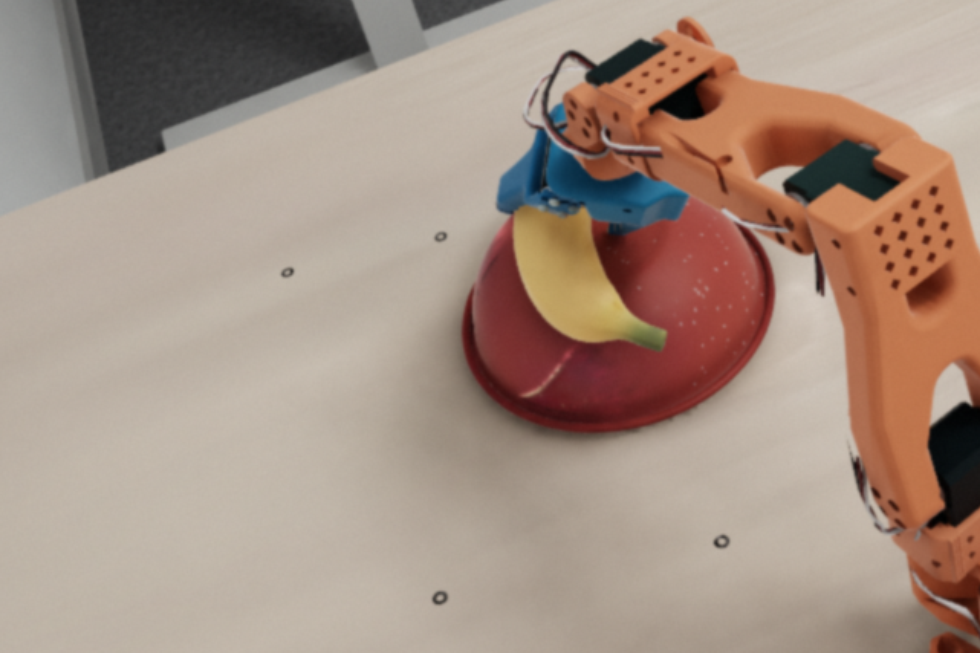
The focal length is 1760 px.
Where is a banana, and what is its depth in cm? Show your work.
Position in the image: (583, 298)
Edge pixels: (539, 312), (603, 270)
Apparent span = √((603 − 539)² + (312 − 270)²) = 77 px
Actual span ≈ 3.6 cm
Distance = focal length × actual span / apparent span = 1760 × 3.6 / 77 = 82.3 cm
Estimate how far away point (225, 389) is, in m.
0.934
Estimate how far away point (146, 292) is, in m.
1.002
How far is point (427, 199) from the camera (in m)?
1.007
